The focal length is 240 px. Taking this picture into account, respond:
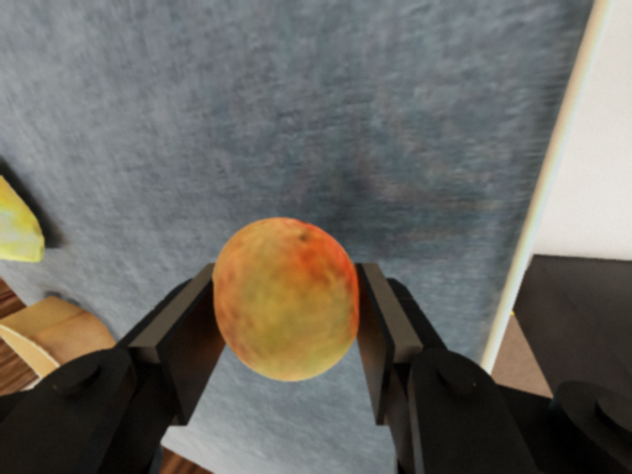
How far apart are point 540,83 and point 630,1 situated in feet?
1.337

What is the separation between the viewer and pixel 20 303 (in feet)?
1.826

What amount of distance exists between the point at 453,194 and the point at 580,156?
418 mm

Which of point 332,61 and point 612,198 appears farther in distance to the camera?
point 612,198

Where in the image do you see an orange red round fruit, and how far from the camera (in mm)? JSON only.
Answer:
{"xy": [286, 303], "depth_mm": 55}

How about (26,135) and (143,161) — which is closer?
(143,161)

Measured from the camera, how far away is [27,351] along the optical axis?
1.058 ft

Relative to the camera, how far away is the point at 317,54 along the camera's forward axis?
0.089 m

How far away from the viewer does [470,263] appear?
10.6 cm

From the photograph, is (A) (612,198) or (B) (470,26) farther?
(A) (612,198)

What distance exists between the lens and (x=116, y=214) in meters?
0.181

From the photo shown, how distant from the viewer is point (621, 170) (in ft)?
1.088

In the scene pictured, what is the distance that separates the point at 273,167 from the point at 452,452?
114 mm

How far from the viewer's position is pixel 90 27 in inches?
4.55

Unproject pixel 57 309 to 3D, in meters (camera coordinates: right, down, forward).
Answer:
(-0.327, 0.091, 0.298)

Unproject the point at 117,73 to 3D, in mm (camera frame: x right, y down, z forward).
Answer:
(-103, -85, 122)

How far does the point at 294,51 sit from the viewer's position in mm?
91

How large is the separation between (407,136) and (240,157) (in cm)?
8.0
